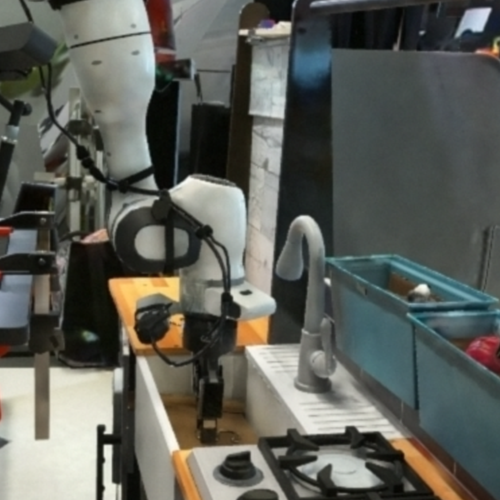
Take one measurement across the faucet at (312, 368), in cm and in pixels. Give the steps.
Real size: about 7.8 cm
Endpoints: (312, 332), (312, 393)
Apparent size = 393 - 332 = 61 px
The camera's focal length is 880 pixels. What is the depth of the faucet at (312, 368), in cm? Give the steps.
Distance = focal length * real size / apparent size = 880 * 7.8 / 61 = 112.5 cm
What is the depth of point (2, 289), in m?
1.088
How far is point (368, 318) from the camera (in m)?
1.040
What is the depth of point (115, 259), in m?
2.774
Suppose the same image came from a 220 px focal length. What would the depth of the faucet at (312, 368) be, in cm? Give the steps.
Distance = focal length * real size / apparent size = 220 * 7.8 / 61 = 28.1 cm
